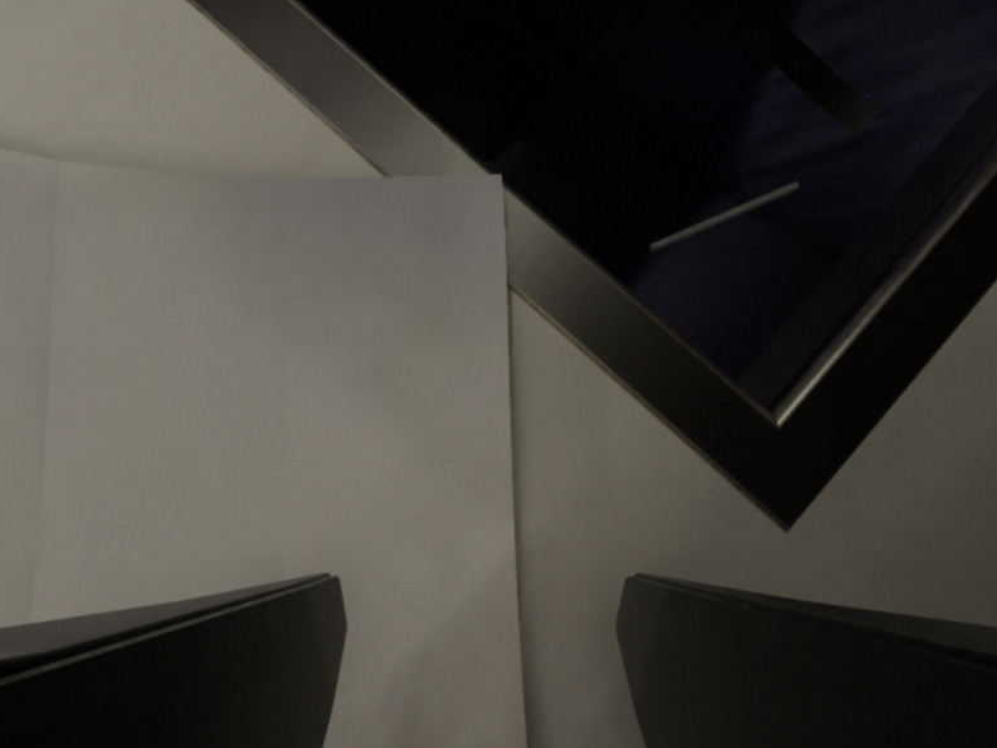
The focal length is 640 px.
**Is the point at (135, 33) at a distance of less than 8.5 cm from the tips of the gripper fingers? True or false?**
false

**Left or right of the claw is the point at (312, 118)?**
left

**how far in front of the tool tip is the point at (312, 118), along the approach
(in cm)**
10.6 cm

